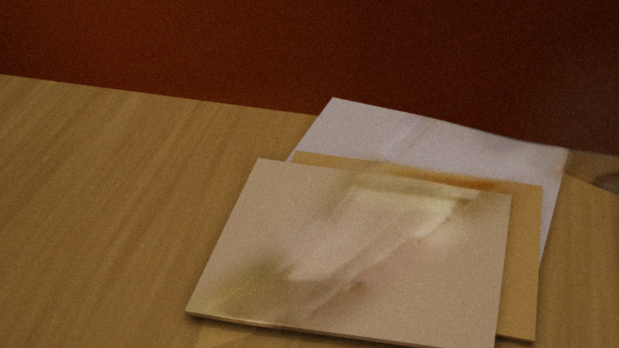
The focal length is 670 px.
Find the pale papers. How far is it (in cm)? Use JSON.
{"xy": [387, 203], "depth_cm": 36.7}
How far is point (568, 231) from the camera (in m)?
0.36
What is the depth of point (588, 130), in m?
1.27
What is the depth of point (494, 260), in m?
0.34
